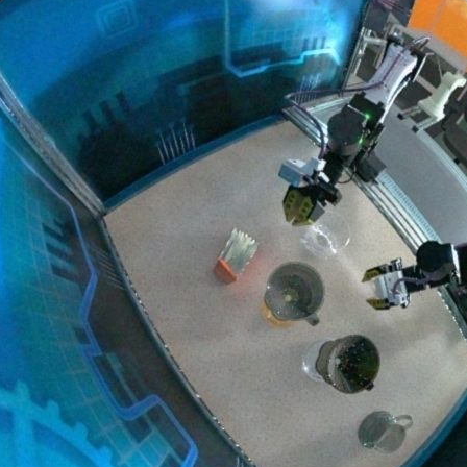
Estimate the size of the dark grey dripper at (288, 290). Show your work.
Physical size ≈ 10.6 cm
Edge pixels: (265, 287), (325, 296)
Size in the image = √((325 - 265)² + (296 - 287)²) = 61 px
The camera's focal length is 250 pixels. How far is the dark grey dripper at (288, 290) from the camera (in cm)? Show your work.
Depth = focal length × physical size / size in the image = 250 × 10.6 / 61 = 43.4 cm
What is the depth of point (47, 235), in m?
0.312
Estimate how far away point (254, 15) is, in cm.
40.2
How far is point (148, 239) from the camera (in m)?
0.618
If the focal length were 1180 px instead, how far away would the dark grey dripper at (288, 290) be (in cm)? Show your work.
Depth = focal length × physical size / size in the image = 1180 × 10.6 / 61 = 205.0 cm
